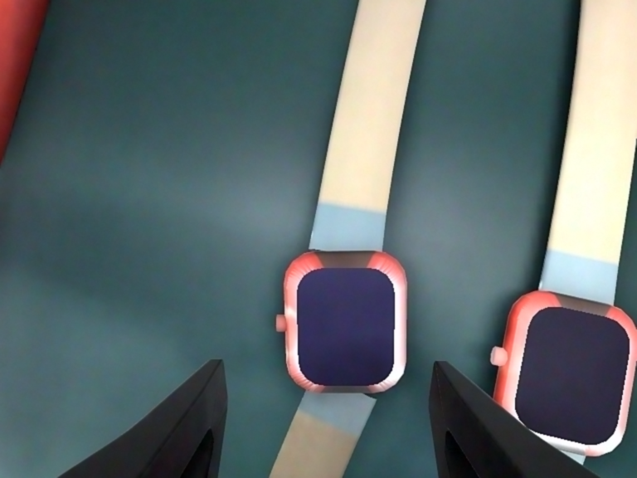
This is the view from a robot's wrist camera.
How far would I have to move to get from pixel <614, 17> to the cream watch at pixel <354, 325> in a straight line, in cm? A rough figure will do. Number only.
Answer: 12
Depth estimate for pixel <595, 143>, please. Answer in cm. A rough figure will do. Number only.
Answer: 14
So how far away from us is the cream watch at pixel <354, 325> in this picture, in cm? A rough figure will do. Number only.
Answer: 13
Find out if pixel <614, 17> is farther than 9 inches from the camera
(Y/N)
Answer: N
